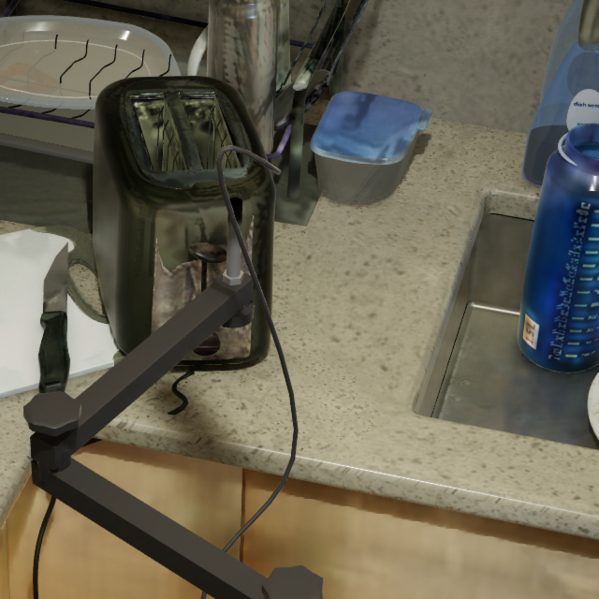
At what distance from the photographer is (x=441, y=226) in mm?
2349

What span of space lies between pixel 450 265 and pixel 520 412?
18.5 cm

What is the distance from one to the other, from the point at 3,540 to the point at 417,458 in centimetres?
44.8

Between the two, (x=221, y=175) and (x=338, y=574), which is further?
(x=338, y=574)

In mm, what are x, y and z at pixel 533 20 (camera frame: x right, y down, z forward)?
(252, -300, 2416)

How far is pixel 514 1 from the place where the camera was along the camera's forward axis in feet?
7.905

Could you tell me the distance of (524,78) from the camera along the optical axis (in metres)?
2.459

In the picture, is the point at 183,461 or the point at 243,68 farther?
the point at 243,68

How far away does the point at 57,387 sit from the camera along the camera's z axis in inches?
81.87

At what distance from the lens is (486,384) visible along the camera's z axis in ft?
7.861

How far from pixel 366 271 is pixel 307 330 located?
0.117 m

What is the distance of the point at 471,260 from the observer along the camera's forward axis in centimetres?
246.7

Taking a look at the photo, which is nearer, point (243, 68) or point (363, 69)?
point (243, 68)

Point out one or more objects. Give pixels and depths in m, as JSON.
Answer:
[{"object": "dark handled knife", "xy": [52, 324], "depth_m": 2.150}, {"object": "blue container lid", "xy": [367, 141], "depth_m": 2.342}, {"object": "black dish rack", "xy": [311, 65], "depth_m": 2.263}]

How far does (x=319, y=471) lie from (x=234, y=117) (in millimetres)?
350

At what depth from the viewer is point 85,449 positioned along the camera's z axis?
2.141 m

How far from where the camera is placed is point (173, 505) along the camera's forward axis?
215.5 cm

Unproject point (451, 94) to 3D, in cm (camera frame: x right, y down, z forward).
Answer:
(16.8, -22.6, 249.4)
